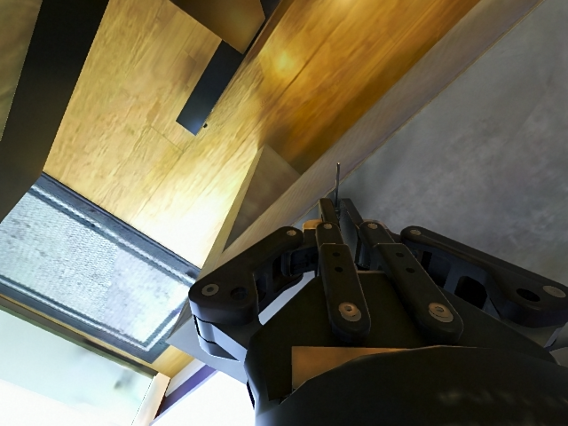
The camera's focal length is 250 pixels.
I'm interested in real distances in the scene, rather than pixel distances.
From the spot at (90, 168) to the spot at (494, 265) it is 1.180 m.
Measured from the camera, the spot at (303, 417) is 0.042 m away.
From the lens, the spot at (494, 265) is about 0.095 m away.
